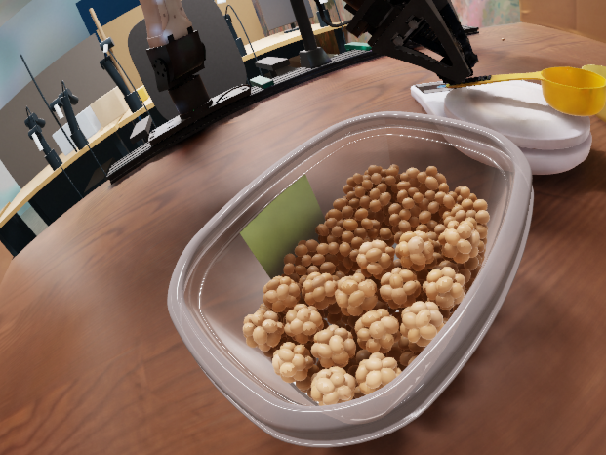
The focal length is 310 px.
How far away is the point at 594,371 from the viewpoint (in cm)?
9.0

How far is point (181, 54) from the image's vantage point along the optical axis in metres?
0.406

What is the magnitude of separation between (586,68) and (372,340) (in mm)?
435

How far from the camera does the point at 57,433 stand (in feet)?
0.501

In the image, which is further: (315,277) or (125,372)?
(125,372)

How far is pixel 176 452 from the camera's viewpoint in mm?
131

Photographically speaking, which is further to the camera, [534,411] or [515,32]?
[515,32]

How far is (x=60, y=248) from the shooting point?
1.286ft

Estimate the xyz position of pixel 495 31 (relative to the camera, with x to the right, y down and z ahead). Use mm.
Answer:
(502, -537, 594)

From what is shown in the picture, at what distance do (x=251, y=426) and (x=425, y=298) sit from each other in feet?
0.361

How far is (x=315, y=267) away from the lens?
0.160 metres

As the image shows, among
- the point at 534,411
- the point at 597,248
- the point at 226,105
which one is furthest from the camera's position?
the point at 226,105

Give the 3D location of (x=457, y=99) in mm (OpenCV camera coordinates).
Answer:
(141, -122, 244)

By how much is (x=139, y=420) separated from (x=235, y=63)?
1448 mm

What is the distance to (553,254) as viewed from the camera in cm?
14.6

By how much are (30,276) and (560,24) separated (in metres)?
1.443

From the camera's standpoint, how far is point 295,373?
11.8 centimetres
